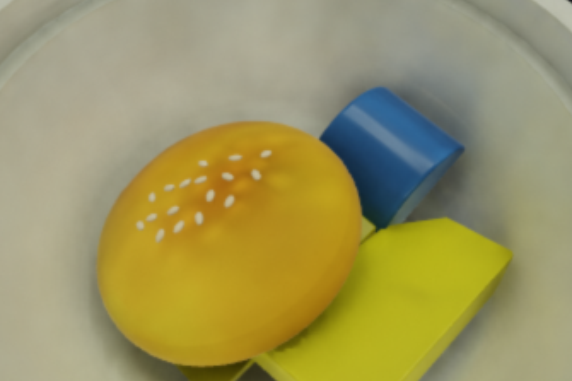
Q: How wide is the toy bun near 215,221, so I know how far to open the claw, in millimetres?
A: approx. 64 millimetres
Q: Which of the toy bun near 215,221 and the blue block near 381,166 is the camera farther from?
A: the blue block
